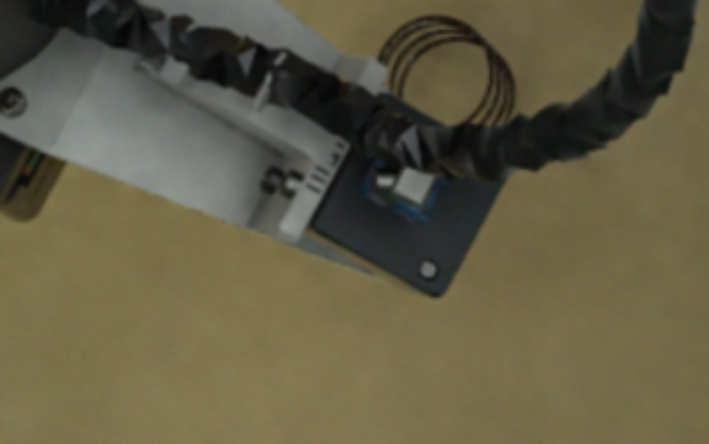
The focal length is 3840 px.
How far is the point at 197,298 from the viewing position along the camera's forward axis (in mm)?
887

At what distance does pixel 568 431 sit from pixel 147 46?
8.04 inches

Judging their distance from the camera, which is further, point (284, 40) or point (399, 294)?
point (399, 294)

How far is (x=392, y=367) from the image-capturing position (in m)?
0.876

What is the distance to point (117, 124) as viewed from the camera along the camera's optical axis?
72.2cm

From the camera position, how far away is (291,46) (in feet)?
2.399

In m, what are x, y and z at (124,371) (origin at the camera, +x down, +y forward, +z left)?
(0.035, 0.888, 0.053)

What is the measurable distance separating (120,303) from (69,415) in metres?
0.028

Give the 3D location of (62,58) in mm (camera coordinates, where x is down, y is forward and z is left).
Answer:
(-31, 720, 55)

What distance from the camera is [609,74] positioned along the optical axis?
650mm

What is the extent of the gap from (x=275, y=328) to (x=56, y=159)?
0.492ft

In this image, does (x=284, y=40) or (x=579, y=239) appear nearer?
(x=284, y=40)

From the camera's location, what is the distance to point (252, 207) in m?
0.732

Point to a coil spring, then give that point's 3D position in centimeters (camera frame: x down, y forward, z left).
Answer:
[463, 28], at (-4.3, 85.9, -2.4)

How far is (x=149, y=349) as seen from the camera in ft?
2.912

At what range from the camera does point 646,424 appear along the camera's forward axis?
0.862m

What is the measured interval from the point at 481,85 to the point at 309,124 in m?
0.175
